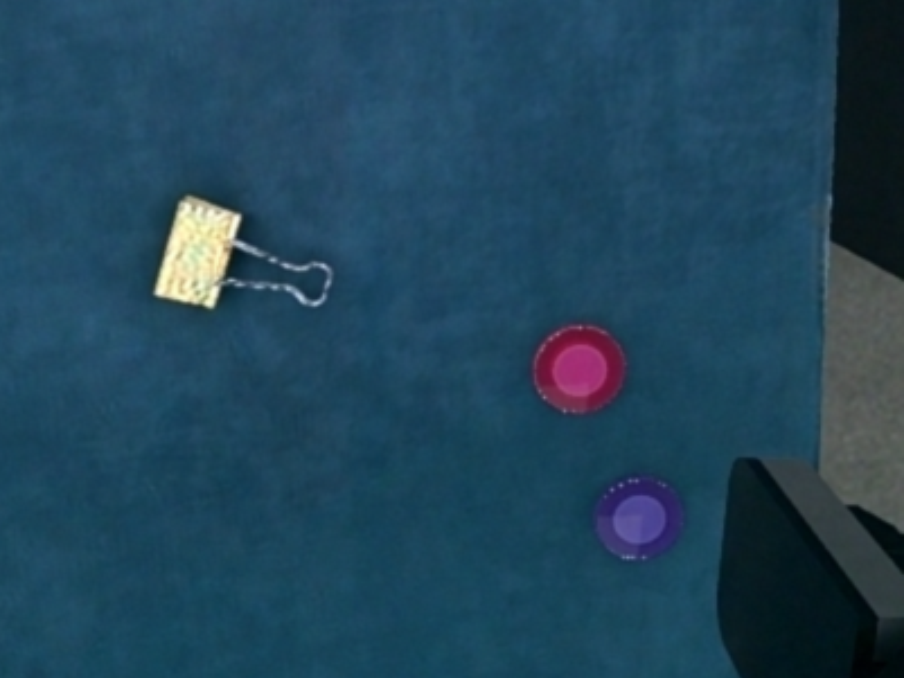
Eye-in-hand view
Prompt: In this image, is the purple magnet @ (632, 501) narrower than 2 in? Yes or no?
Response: Yes.

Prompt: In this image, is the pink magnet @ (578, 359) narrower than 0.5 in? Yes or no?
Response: No.

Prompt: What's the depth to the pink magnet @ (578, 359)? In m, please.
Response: About 0.435 m.

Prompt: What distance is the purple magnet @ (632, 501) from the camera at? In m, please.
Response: About 0.447 m.

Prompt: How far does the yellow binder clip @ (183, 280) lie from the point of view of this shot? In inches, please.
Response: About 16.7 in.

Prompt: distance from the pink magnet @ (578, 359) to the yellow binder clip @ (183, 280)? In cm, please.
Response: About 13.3 cm.

